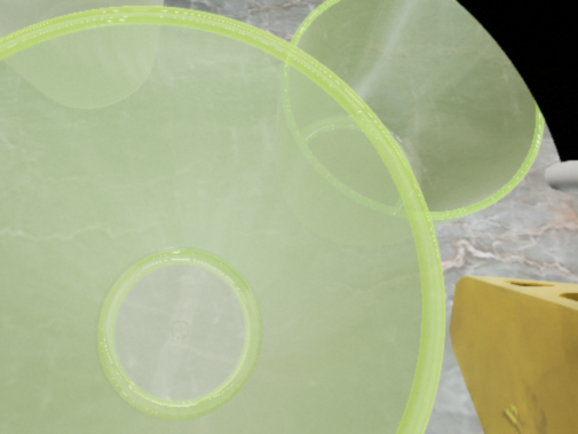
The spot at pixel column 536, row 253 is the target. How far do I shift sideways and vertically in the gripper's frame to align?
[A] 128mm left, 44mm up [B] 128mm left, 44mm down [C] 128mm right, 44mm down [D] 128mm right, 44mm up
C
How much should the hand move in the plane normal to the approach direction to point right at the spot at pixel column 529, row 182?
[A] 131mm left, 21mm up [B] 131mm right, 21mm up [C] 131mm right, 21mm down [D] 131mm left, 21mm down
C
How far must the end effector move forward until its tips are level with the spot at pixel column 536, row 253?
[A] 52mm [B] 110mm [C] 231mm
B
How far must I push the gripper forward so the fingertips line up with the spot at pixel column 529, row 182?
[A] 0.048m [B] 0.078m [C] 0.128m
C
